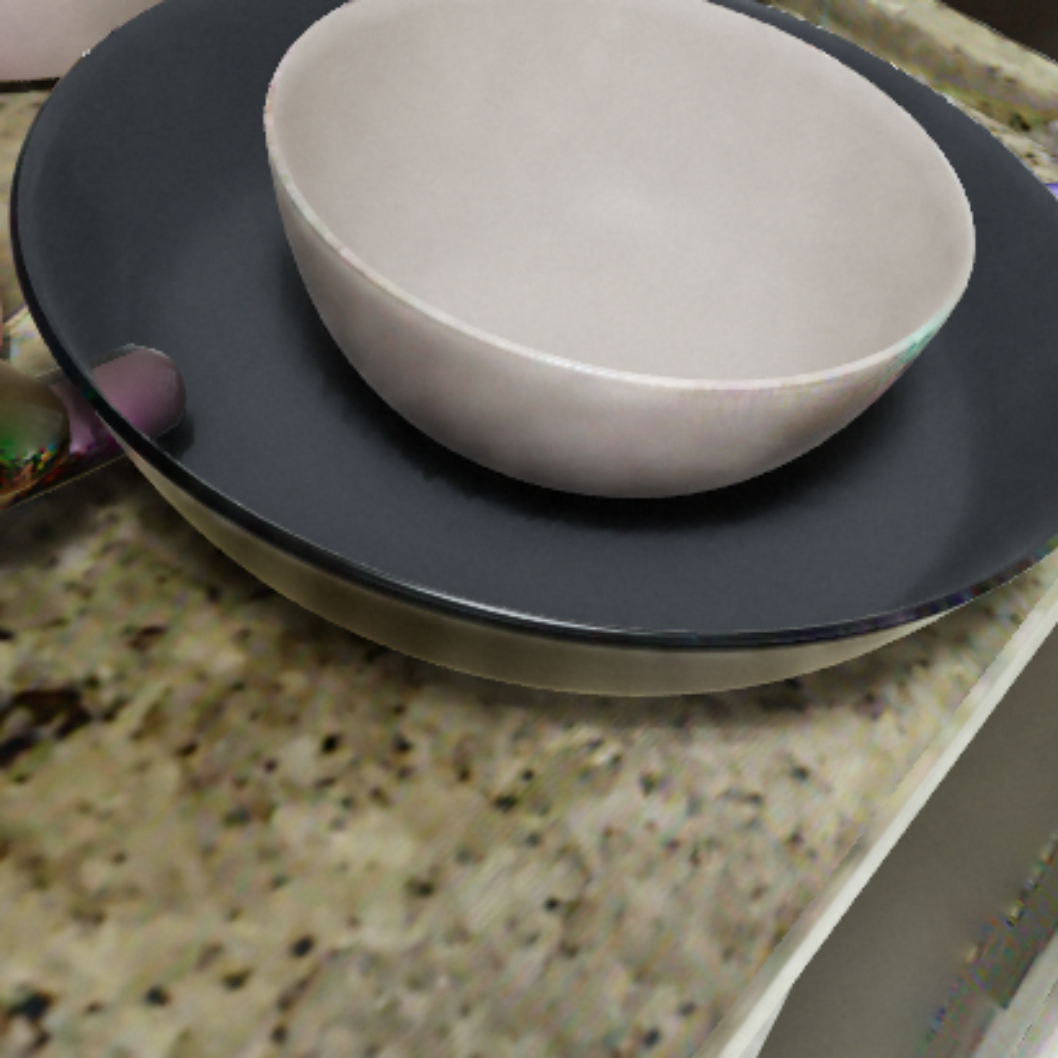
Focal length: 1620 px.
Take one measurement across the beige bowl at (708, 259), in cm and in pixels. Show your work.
Physical size ≈ 14.3 cm
Edge pixels: (266, 141), (936, 332)
Size in pixels = √((936 − 266)² + (332 − 141)²) = 697 px
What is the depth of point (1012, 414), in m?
0.381
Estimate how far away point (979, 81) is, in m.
0.516
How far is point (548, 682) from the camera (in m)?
0.286
